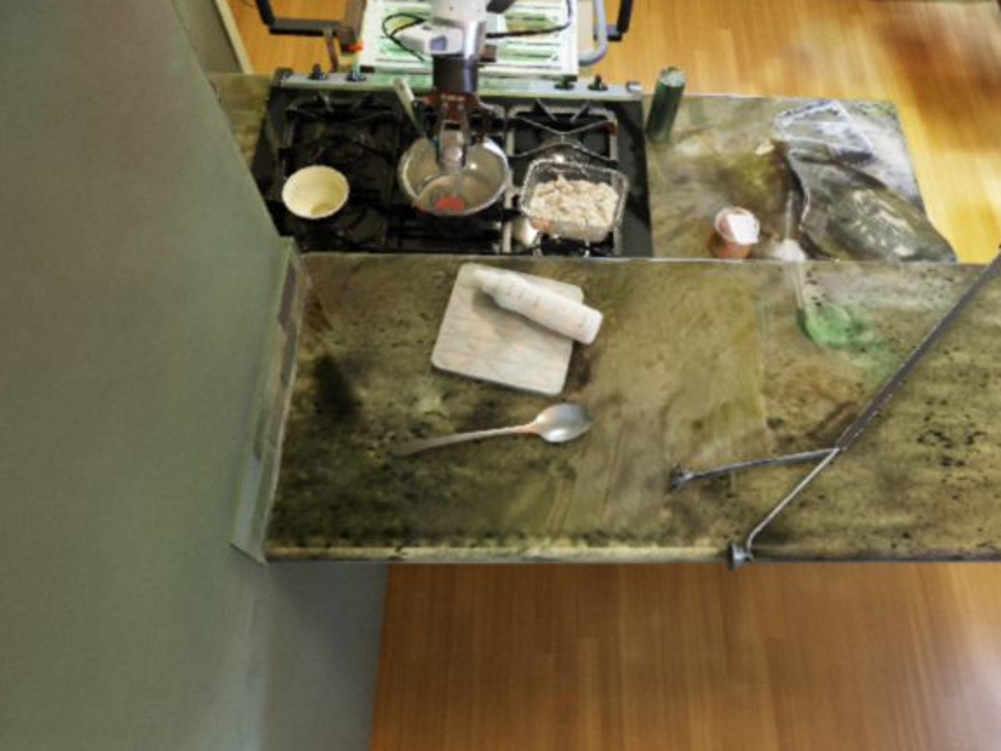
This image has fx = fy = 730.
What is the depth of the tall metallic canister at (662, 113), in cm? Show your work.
True size: about 15.1 cm
Endpoints: (656, 142), (674, 67)
Apparent size = sqrt((674 - 656)^2 + (142 - 67)^2) = 77 px
Distance = focal length * true size / apparent size = 730 * 15.1 / 77 = 143.2 cm
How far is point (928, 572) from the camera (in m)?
2.08
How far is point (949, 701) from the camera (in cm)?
193.7
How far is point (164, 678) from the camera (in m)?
0.71
